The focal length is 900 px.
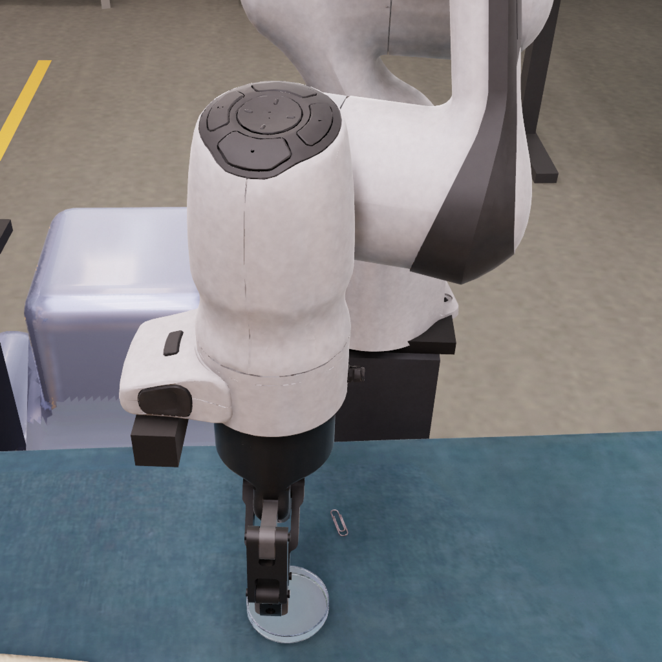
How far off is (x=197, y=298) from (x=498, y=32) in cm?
51.8

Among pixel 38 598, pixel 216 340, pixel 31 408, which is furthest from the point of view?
pixel 31 408

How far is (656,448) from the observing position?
0.81 meters

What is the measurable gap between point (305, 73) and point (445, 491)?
371mm

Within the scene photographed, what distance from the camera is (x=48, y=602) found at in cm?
66.0

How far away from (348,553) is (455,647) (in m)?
0.11

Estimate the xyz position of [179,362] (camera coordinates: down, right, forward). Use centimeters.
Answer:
(1.8, -8.5, 50.5)

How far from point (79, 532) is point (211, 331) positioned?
0.31 metres

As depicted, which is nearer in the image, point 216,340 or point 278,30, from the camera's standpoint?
point 216,340

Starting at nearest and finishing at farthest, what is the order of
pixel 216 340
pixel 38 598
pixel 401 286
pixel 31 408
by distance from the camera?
pixel 216 340 < pixel 38 598 < pixel 401 286 < pixel 31 408

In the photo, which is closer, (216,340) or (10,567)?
(216,340)

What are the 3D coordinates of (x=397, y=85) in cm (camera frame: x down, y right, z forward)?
(-21.6, 5.9, 78.8)

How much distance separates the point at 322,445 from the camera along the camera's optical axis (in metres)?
0.54

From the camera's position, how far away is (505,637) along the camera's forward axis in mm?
650

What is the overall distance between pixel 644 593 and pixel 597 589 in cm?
3.6

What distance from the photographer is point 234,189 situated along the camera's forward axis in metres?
0.41

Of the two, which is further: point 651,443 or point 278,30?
point 651,443

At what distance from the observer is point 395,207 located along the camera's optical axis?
49.2cm

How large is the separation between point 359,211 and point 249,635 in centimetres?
32.9

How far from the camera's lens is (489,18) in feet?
1.52

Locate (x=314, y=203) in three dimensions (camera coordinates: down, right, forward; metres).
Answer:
(-0.060, -0.008, 0.421)

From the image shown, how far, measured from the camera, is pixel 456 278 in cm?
51.6

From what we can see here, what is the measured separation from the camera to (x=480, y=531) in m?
0.72
